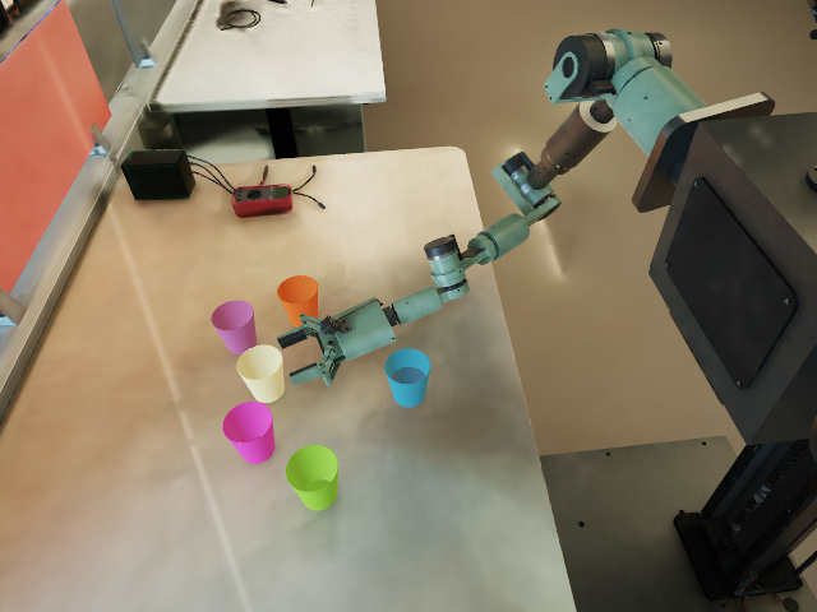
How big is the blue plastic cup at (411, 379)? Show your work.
Real size: about 10.0 cm
Edge pixels: (402, 349), (419, 404)
Apparent size = sqrt((419 - 402)^2 + (404 - 349)^2) = 58 px
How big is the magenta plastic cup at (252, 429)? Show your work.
Real size: about 9.7 cm
Edge pixels: (235, 406), (271, 453)
Apparent size = sqrt((271 - 235)^2 + (453 - 406)^2) = 59 px
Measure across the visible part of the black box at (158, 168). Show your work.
Real size: about 12.2 cm
Edge pixels: (158, 150), (158, 200)
Apparent size = 200 - 150 = 50 px
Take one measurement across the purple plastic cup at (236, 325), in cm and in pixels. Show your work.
Real size: about 7.3 cm
Edge pixels: (219, 336), (253, 316)
Apparent size = sqrt((253 - 219)^2 + (336 - 316)^2) = 39 px
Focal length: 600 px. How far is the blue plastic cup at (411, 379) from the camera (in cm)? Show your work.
Depth = focal length * real size / apparent size = 600 * 10.0 / 58 = 103.4 cm
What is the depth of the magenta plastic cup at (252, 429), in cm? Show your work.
Depth = focal length * real size / apparent size = 600 * 9.7 / 59 = 98.6 cm
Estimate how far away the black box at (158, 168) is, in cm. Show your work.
Depth = focal length * real size / apparent size = 600 * 12.2 / 50 = 146.4 cm
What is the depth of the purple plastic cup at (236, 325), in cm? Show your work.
Depth = focal length * real size / apparent size = 600 * 7.3 / 39 = 112.3 cm
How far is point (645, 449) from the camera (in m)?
1.40
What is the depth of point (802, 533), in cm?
109.2
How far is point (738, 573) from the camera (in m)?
1.12
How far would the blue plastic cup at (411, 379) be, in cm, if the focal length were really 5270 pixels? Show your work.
Depth = focal length * real size / apparent size = 5270 * 10.0 / 58 = 908.6 cm
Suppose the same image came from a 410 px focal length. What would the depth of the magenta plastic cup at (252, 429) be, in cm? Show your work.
Depth = focal length * real size / apparent size = 410 * 9.7 / 59 = 67.4 cm
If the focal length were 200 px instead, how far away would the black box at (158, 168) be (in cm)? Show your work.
Depth = focal length * real size / apparent size = 200 * 12.2 / 50 = 48.8 cm
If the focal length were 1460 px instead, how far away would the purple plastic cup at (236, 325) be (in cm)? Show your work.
Depth = focal length * real size / apparent size = 1460 * 7.3 / 39 = 273.3 cm
